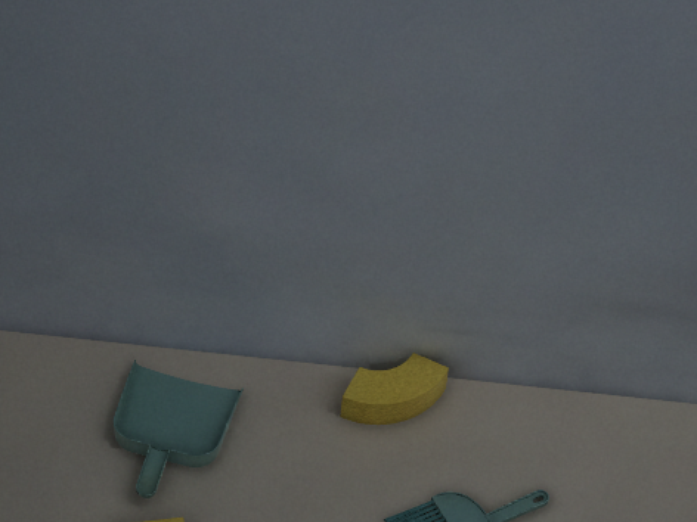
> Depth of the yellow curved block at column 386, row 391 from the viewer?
12.6 ft
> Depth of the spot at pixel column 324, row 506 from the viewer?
12.5 ft
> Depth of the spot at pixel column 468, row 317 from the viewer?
12.5 ft
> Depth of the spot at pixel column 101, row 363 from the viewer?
12.8 ft
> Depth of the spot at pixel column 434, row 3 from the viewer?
10.9 ft
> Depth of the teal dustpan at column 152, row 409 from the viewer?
12.7 ft
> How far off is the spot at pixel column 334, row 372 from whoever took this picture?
12.8 ft
